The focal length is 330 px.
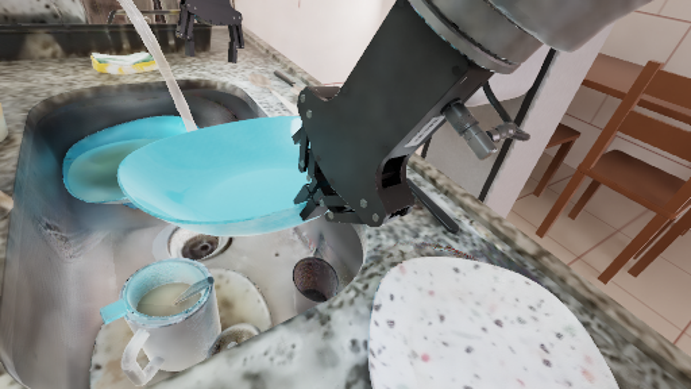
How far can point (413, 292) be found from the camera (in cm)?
29.3

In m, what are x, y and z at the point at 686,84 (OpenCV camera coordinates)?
(1.202, -0.388, 1.166)

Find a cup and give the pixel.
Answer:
[141, 299]

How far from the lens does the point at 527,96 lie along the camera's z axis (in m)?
0.616

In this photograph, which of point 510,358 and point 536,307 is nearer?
point 510,358

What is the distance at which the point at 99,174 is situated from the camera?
0.527 meters

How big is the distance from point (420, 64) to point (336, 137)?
0.059 meters

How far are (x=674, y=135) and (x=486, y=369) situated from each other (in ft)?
4.988

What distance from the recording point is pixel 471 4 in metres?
0.098

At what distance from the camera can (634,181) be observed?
1.439 meters

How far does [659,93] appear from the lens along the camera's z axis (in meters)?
1.231

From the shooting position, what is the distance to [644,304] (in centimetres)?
147.6

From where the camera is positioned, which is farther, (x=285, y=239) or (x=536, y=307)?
(x=285, y=239)

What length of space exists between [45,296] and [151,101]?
0.408 m

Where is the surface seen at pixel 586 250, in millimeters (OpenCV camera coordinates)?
(1251, 291, 1717)

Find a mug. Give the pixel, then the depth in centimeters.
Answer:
(176, 341), 31.8 centimeters

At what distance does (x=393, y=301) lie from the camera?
0.919 ft

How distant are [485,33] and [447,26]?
12 mm

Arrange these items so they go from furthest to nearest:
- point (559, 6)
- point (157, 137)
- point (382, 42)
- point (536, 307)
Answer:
point (157, 137), point (536, 307), point (382, 42), point (559, 6)
